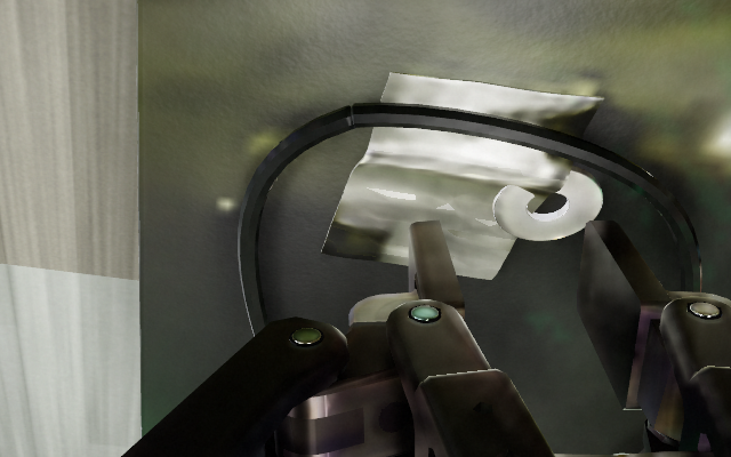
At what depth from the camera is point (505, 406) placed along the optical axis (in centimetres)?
9.8

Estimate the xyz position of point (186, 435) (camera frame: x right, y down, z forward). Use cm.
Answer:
(-2.2, 2.5, 10.0)

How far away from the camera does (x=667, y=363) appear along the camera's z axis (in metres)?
0.13

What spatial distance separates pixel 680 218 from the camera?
0.534 ft

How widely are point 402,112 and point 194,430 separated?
0.07 metres

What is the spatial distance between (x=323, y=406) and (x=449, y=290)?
32 mm

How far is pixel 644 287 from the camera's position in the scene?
139mm

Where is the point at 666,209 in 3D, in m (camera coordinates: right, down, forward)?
(0.059, -0.004, 0.161)

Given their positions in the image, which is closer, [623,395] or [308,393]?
[308,393]

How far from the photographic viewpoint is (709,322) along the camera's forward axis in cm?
12.3

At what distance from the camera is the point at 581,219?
170mm

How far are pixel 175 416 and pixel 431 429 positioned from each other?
0.106 feet

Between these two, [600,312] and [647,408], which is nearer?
[647,408]

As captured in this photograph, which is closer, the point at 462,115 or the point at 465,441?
the point at 465,441

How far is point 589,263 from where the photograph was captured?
0.17m

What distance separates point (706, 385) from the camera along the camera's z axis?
10.3 centimetres

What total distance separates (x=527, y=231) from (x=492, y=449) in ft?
0.29
